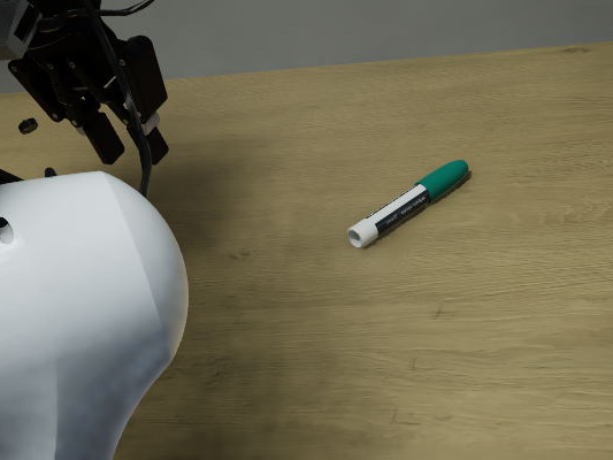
Given 2.7 metres, is the spot at <239, 251> nearer the camera than that?
1: No
2: Yes
2: Yes
Between the spot at <400, 390> and the whiteboard marker at pixel <400, 212>, what's closest to the camera?
1: the whiteboard marker at pixel <400, 212>
2: the spot at <400, 390>
2: the spot at <400, 390>
Where along the depth axis is the spot at <25, 406>, counting from the camera?
1: 0.33 metres
2: 0.66 metres
2: 0.66 metres
Say whether the spot at <122, 409> sits closer to the lens than the spot at <323, 62> does.
1: No
2: Yes
2: Yes
How far is the whiteboard marker at pixel <400, 212> located from the spot at <323, 62>?
1: 0.75 metres
2: 1.34 metres
1: 0.75 metres
Can you tell how far the spot at <596, 129> is from the camera?
1: 1.86 metres
2: 0.92 metres
3: 1.31 metres
4: 0.65 metres
3: 1.31 metres
Please tell me the depth of the spot at <331, 191> as seen from the camera.
1: 0.76 metres
2: 1.32 metres
3: 0.44 metres
4: 0.25 metres
2: 1.32 metres
